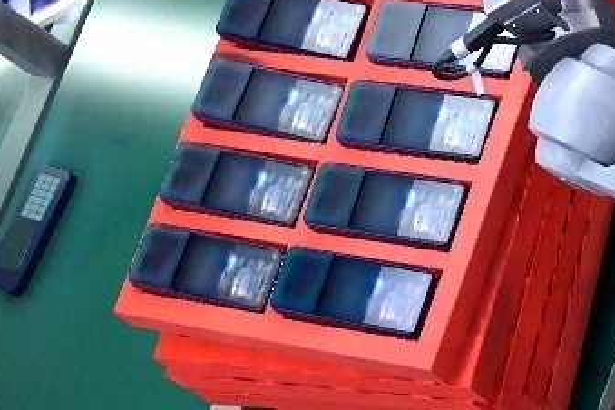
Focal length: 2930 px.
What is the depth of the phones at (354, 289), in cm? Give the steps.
Real size ≈ 5.5 cm
Edge pixels: (347, 328), (361, 258)
Size in pixels = sqrt((361 - 347)^2 + (328 - 258)^2) = 71 px
Distance = focal length * real size / size in pixels = 2930 * 5.5 / 71 = 227.0 cm
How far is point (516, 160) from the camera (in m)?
2.18
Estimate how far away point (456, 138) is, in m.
2.19
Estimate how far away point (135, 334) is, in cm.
257.1
